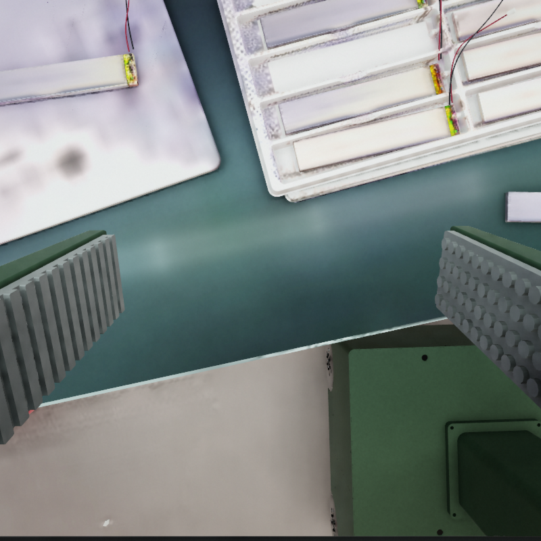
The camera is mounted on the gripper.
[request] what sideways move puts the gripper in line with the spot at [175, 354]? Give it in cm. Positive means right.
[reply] -7.8
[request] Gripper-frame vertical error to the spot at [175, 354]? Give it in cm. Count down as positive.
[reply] 12.6
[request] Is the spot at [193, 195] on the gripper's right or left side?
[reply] left
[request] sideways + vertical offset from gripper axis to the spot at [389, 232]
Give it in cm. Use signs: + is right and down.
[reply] [9.4, 3.3]
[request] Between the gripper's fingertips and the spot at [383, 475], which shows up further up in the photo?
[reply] the gripper's fingertips
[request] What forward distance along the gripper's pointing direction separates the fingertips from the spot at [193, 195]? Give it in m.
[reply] 0.202
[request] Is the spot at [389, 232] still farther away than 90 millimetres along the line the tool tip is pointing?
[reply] yes
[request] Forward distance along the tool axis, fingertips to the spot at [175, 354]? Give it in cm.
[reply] 16.4
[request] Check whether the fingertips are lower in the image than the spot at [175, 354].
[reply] no
